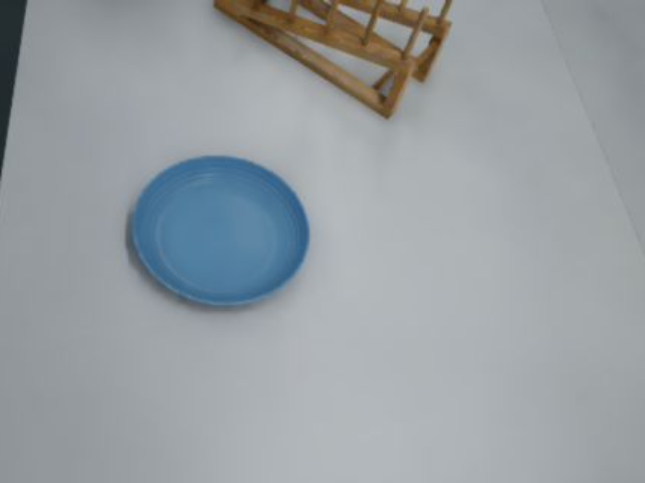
The blue plate at column 246, row 236 is at a depth of 797 millimeters.
In camera coordinates, the wooden plate rack at column 364, row 39 has a depth of 888 millimeters.
Pixel column 162, row 227 has a depth from the camera of 781 millimeters.
Measured from the camera, pixel column 446, row 252 is 851 millimeters away.
Relative to the camera, pixel column 77, row 106 sits at a depth of 853 millimeters.
